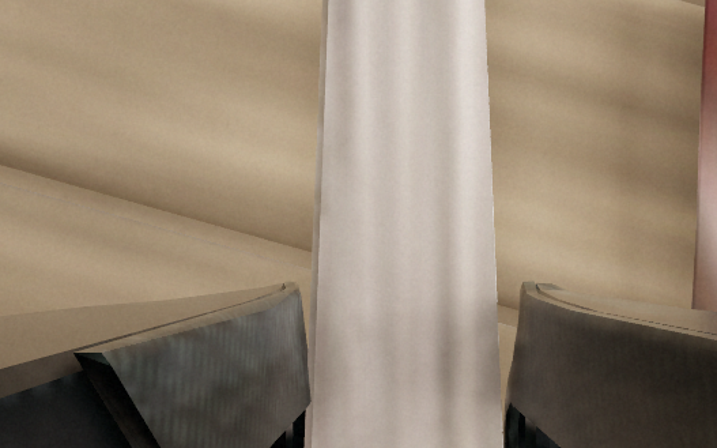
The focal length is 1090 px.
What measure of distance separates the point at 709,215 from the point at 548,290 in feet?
0.112

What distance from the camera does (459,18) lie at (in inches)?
3.29

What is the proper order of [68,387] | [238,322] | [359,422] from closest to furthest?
[68,387], [238,322], [359,422]

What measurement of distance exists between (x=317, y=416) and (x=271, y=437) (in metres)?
0.017

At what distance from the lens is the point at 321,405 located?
0.082m

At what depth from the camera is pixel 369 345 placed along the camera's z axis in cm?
8.2

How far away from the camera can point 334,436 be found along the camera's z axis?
82 mm

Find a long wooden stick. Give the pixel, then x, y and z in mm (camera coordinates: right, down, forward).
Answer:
[421, 67], at (5, -12, 83)

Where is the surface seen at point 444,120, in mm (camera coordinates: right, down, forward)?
(7, -8, 83)

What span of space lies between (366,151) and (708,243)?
4.9cm

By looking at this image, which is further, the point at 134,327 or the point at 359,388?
the point at 359,388

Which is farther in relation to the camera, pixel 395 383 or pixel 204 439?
pixel 395 383

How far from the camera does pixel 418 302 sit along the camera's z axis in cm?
8.2

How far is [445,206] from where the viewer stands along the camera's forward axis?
83mm

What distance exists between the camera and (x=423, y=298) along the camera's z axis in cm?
8.2

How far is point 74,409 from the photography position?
1.34 inches

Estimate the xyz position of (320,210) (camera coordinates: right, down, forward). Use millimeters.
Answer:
(-3, -1, 83)
